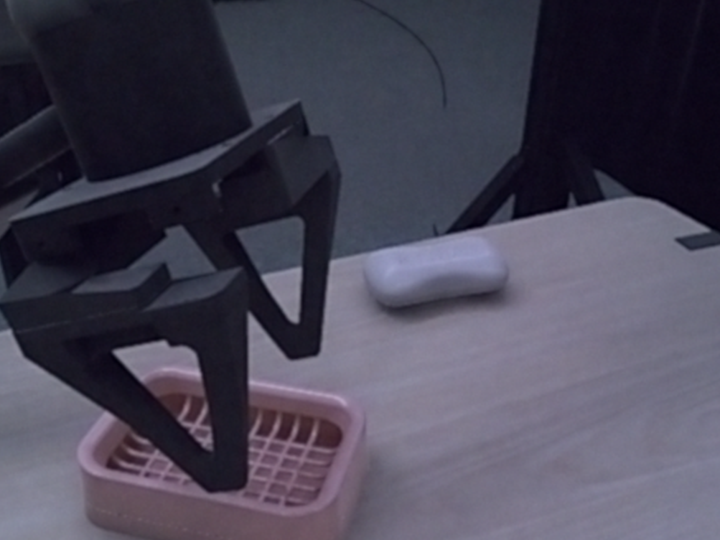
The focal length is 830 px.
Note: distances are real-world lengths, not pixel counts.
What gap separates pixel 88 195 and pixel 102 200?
12 millimetres

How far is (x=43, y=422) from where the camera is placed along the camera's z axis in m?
0.43

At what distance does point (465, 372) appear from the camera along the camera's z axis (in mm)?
473

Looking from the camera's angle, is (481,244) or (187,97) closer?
(187,97)

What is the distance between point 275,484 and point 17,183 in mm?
170

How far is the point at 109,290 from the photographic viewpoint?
0.724 ft

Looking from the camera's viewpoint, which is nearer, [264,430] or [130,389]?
[130,389]

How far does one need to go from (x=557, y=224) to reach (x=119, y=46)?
46.0 cm

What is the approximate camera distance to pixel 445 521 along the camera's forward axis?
0.37 meters

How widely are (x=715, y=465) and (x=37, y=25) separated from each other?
0.36 metres

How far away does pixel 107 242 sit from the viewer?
0.25 m

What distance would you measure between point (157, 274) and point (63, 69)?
6.7cm

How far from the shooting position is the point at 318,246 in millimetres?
326

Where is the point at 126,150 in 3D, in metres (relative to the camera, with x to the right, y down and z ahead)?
(-0.069, -0.035, 0.246)

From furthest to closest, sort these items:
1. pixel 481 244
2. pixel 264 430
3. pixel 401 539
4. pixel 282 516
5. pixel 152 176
pixel 481 244, pixel 264 430, pixel 401 539, pixel 282 516, pixel 152 176

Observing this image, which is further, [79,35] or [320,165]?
[320,165]

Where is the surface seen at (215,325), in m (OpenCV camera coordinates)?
(-0.038, 0.015, 0.216)

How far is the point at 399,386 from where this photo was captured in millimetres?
461

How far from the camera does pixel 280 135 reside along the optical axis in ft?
0.91

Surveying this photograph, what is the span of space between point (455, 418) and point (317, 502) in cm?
12.2

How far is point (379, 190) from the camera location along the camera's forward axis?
2.20 meters

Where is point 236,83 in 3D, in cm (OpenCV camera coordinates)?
(-3.9, -5.8, 26.5)

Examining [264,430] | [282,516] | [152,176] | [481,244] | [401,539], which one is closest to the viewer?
[152,176]
